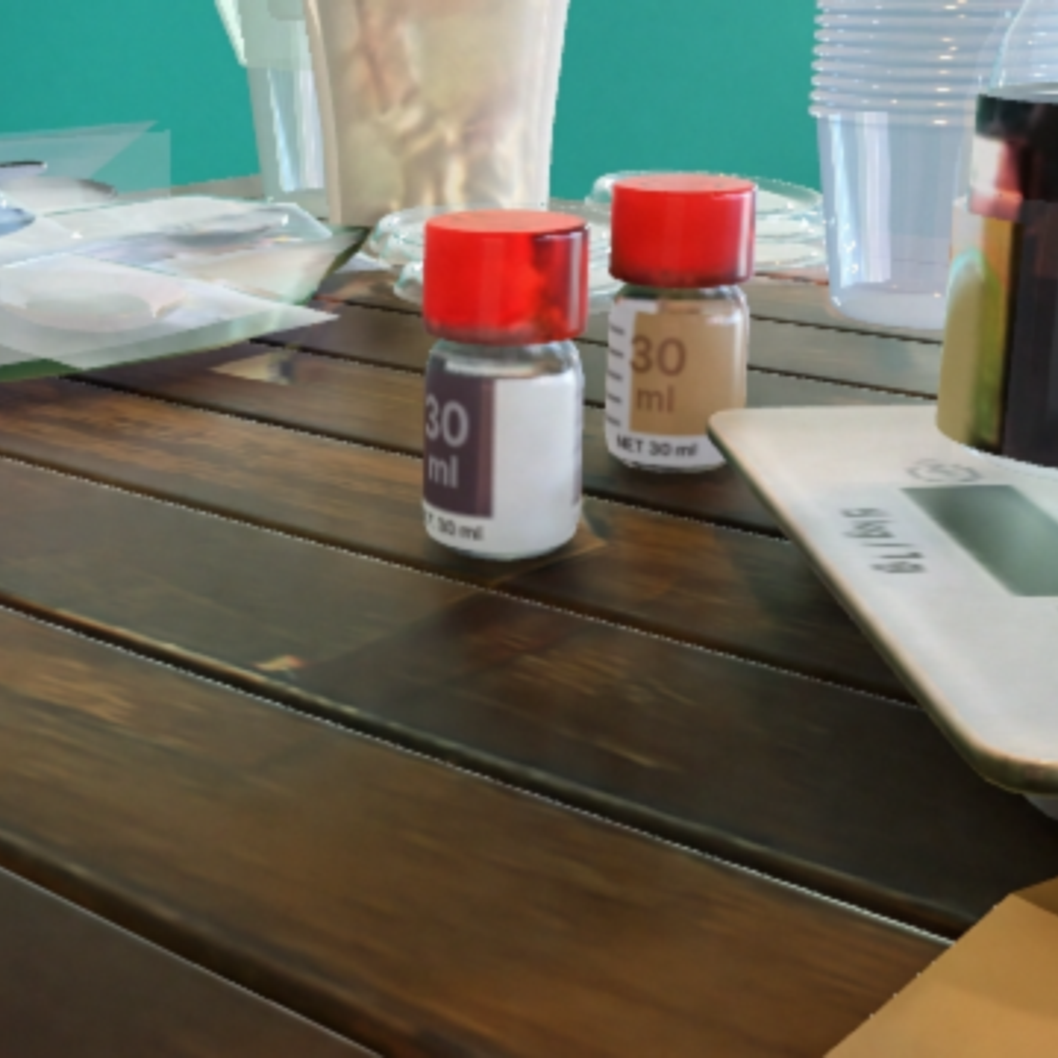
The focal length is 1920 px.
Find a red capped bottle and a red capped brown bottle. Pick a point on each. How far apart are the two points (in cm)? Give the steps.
Red capped bottle: at (530, 442), depth ≈ 29.5 cm
Red capped brown bottle: at (703, 339), depth ≈ 34.0 cm
Difference in the image plane ≈ 4.0 cm
Depth difference = 34.0 − 29.5 = 4.5 cm
Straight-line distance = √(difference in the image plane² + depth difference²) = √(4.0² + 4.5²) = 6.0 cm
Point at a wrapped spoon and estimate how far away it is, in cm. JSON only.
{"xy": [101, 239], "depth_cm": 46.7}
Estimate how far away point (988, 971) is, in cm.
17.7
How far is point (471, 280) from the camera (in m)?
0.288
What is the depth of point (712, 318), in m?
0.339
